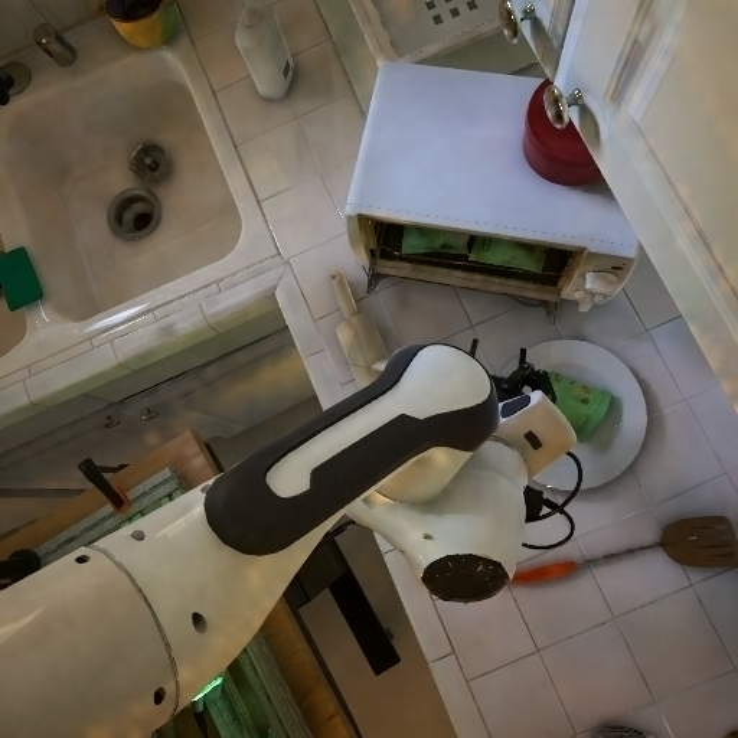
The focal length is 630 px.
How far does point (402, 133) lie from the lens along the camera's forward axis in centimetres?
80.3

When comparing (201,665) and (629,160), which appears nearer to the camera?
(201,665)

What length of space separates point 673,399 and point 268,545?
2.386 feet

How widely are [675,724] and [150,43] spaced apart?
1309 millimetres

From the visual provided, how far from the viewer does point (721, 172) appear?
12.94 inches

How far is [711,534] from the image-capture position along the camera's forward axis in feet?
2.729

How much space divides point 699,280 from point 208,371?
0.980 meters

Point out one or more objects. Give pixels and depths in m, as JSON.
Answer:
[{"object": "white soap bottle", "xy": [273, 68], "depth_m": 0.994}, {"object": "orange handled slotted spatula", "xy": [676, 545], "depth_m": 0.851}, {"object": "wooden rolling pin", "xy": [345, 333], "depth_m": 0.919}]

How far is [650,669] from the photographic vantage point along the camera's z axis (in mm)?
836

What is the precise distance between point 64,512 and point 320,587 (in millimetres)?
552

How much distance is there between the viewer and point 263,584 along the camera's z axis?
0.367 m

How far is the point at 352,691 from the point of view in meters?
1.732

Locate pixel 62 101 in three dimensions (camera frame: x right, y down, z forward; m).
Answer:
(-0.551, -0.481, 1.141)

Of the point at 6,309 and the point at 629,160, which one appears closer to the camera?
the point at 629,160

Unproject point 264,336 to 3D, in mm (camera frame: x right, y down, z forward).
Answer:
(-200, -62, 1214)

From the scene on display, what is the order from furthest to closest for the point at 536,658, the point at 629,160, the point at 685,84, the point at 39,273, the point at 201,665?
1. the point at 39,273
2. the point at 536,658
3. the point at 629,160
4. the point at 201,665
5. the point at 685,84

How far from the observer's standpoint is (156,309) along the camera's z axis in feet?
3.346

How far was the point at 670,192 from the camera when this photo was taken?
0.391 m
